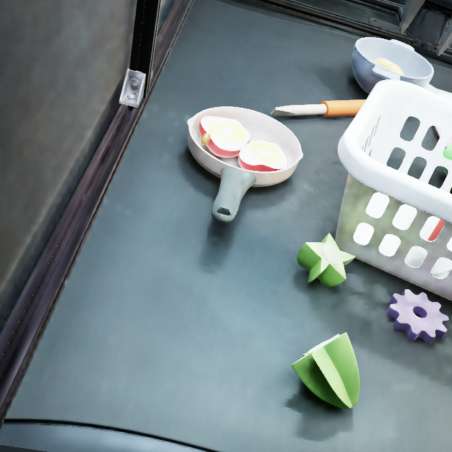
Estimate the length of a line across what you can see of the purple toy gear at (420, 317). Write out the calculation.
Physical size ≈ 5.4 cm
Endpoints: (391, 298), (444, 334)
Size in the image = √((444 - 391)² + (334 - 298)²) = 64 px
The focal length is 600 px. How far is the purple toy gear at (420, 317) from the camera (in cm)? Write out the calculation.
Distance from the camera = focal length × physical size / size in the image = 600 × 5.4 / 64 = 50.6 cm
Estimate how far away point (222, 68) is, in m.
0.784
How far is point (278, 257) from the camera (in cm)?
53.1
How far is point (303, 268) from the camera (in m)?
0.530
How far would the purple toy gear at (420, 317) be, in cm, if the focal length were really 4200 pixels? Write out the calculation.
Distance from the camera = focal length × physical size / size in the image = 4200 × 5.4 / 64 = 354.4 cm
